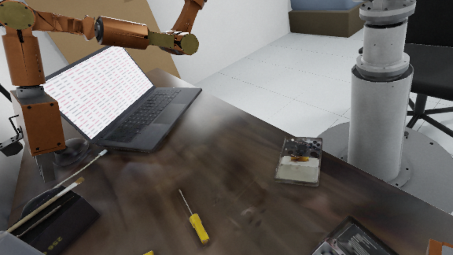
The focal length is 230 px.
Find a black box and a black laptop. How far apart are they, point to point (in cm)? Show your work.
Black box: pixel (56, 242), depth ≈ 42.4 cm
Black laptop: pixel (107, 86), depth ≈ 75.2 cm
Gap in the image plane ≈ 32.9 cm
Depth gap = 75.2 - 42.4 = 32.8 cm
Distance = √(gap in the image plane² + depth gap²) = √(32.9² + 32.8²) = 46.5 cm
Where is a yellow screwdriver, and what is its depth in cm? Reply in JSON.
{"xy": [193, 219], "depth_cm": 41.1}
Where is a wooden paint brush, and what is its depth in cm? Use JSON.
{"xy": [13, 227], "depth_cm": 42.2}
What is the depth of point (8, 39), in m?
0.37
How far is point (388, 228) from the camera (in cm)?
34.5
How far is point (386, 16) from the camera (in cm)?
55.4
